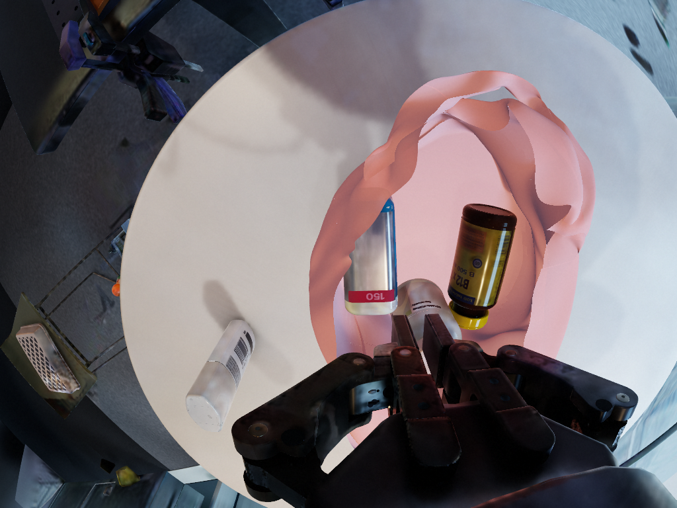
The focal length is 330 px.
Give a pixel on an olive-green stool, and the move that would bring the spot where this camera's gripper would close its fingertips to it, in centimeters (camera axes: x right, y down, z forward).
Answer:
[69, 401], offset (-116.6, 57.5, 79.4)

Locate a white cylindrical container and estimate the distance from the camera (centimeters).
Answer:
[230, 355], 28.3 centimeters

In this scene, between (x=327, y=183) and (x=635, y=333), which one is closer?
(x=327, y=183)

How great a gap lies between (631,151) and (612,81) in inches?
3.11

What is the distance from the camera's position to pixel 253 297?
32.5 centimetres

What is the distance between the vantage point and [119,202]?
4.611ft

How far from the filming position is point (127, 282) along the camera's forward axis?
32.9 centimetres

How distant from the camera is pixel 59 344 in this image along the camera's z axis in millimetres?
856

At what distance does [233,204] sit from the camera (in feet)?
0.956

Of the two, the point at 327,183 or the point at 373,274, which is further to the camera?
the point at 327,183

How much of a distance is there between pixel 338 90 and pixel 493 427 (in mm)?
258

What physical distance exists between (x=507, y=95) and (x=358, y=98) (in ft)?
0.440

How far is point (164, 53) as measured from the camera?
301 millimetres

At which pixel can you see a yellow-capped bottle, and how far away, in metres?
(496, 235), 0.238 metres

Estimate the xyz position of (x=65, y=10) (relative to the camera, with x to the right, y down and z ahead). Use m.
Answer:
(-0.312, -0.278, 0.209)

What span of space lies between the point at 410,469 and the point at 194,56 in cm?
153.9

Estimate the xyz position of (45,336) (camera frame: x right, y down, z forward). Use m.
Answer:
(-1.038, 0.291, 0.817)

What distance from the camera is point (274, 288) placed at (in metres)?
0.320

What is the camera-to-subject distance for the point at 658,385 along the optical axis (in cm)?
37.0

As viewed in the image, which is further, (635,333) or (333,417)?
(635,333)
